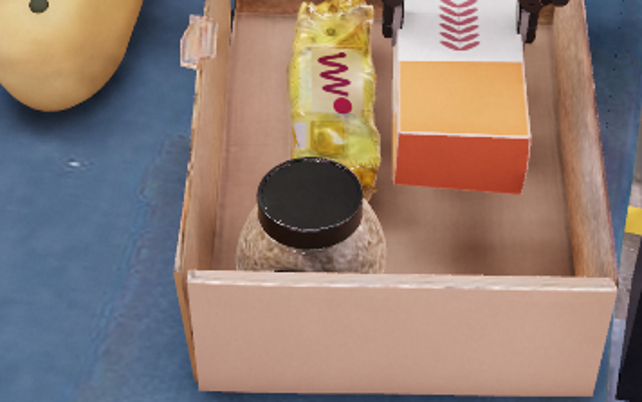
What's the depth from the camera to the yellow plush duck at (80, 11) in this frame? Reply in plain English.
The distance between the lens and the yellow plush duck at (80, 11) is 1.185 metres.
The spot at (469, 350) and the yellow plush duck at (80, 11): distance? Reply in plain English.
The yellow plush duck at (80, 11) lies at a distance from the spot at (469, 350) of about 0.365 metres.
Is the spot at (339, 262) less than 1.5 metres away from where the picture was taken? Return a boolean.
True
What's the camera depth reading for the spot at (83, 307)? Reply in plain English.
From the lens, the spot at (83, 307) is about 1.127 metres away.
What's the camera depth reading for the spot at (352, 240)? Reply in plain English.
From the viewpoint of this photo, the spot at (352, 240) is 1.060 metres away.
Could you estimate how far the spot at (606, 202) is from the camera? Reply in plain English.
Relative to the camera, the spot at (606, 202) sits at a depth of 1.045 metres.
